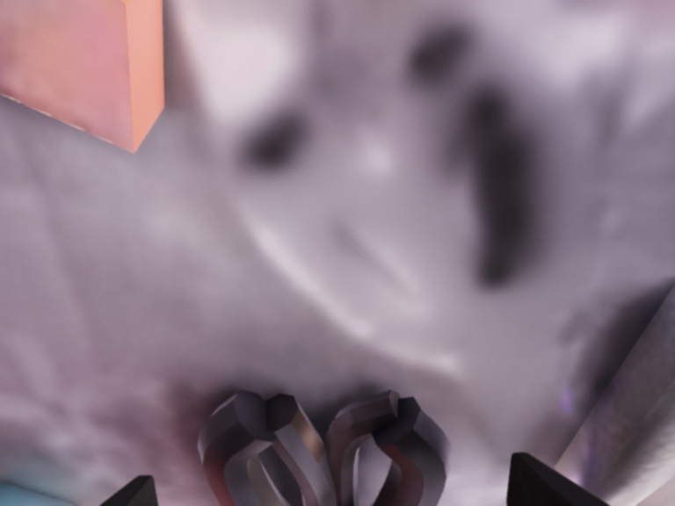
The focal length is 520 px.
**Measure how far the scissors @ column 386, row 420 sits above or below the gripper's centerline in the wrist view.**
Up: 0.8 centimeters

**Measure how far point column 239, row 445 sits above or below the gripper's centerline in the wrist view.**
Up: 0.5 centimeters

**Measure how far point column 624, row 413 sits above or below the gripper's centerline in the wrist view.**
Up: 0.7 centimeters

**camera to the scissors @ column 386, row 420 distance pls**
Approx. 11.5 centimeters

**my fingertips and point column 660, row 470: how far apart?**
Approx. 8.1 centimeters

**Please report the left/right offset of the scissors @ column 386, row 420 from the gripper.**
Right: 1.2 centimeters

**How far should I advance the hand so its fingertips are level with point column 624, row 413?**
Approx. 1.3 centimeters

